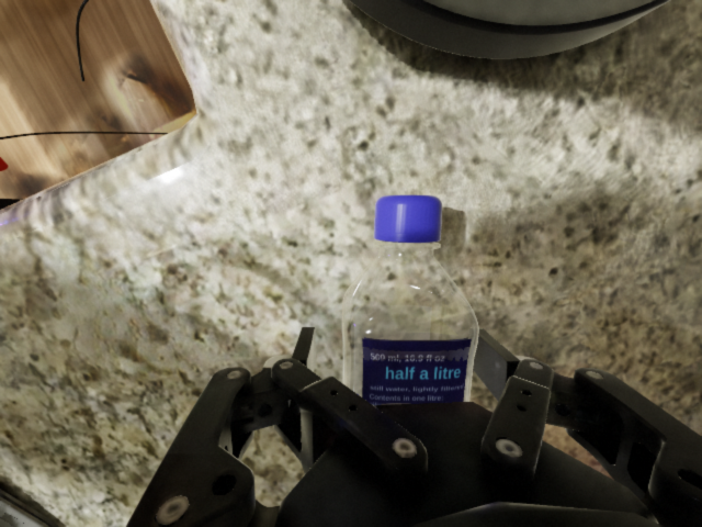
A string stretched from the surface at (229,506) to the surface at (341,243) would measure 13 centimetres.
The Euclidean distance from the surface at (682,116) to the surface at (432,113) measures 14 centimetres.
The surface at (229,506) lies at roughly 6 centimetres from the camera.
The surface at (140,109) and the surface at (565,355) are 127 centimetres apart.
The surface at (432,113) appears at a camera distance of 15 centimetres.
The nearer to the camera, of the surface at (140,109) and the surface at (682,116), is the surface at (682,116).
